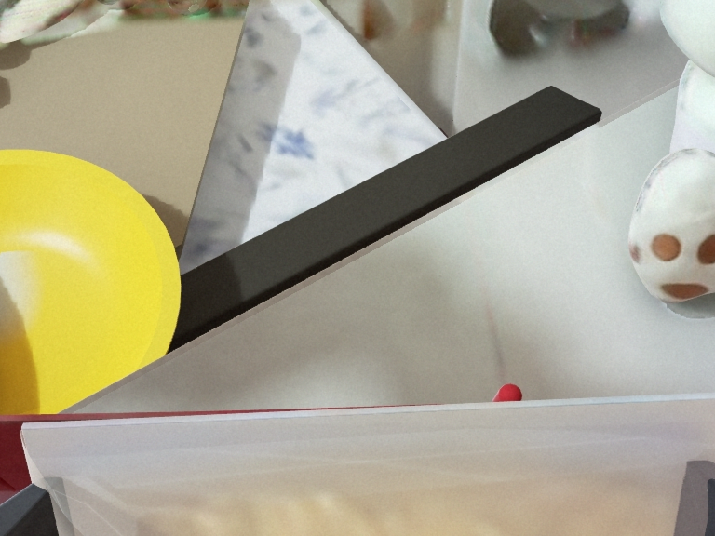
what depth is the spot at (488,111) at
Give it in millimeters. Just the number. 782
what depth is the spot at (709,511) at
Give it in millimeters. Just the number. 103
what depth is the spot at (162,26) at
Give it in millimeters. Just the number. 716
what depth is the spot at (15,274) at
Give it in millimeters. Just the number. 584
